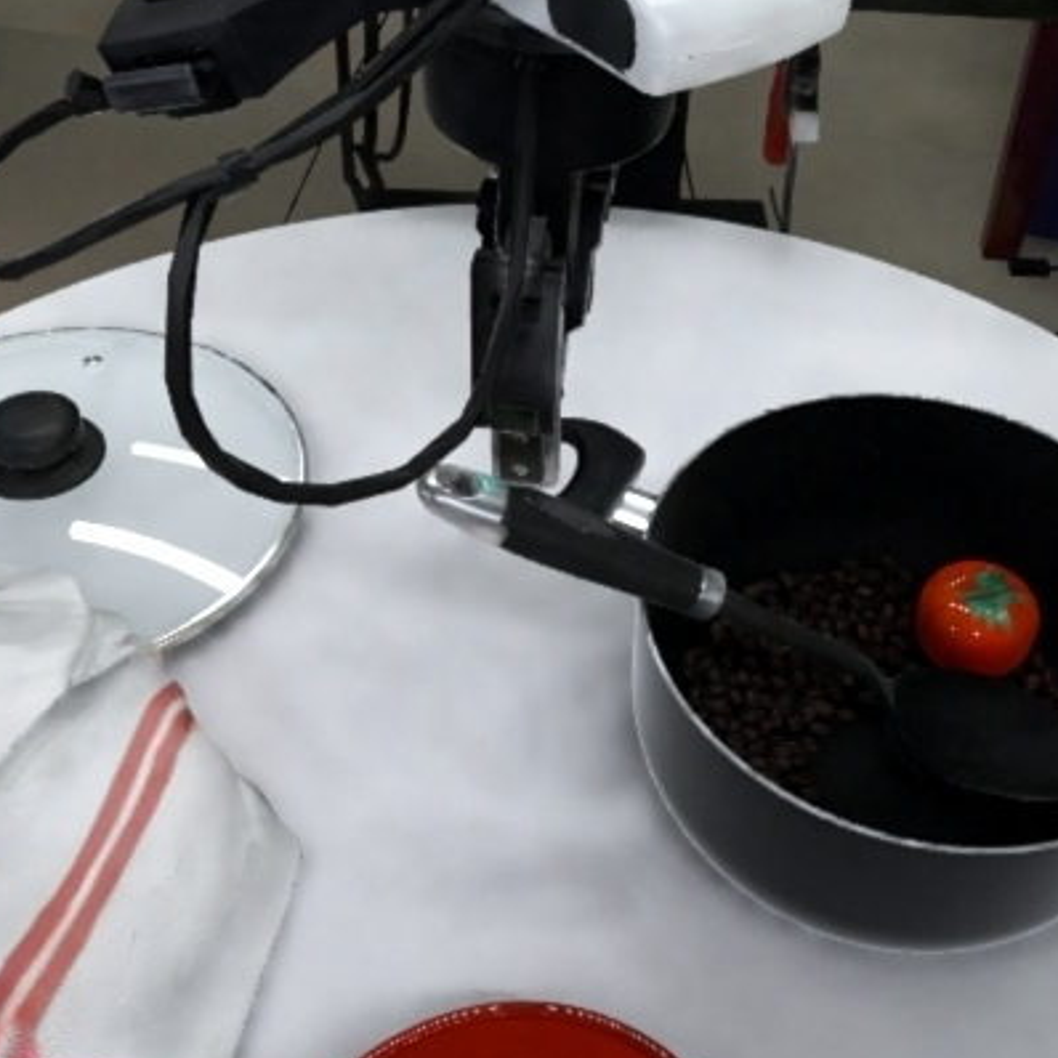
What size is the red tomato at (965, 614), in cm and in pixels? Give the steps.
Actual size ≈ 5.8 cm
Edges: (917, 605), (1039, 628)
Apparent size = √((1039 - 917)² + (628 - 605)²) = 124 px
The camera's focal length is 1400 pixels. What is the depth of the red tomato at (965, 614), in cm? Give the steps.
Distance = focal length × actual size / apparent size = 1400 × 5.8 / 124 = 65.5 cm
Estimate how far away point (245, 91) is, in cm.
34.3
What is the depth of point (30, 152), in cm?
215.2
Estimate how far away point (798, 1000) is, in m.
0.56
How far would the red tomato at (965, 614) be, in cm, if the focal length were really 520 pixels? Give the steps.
Distance = focal length × actual size / apparent size = 520 × 5.8 / 124 = 24.3 cm
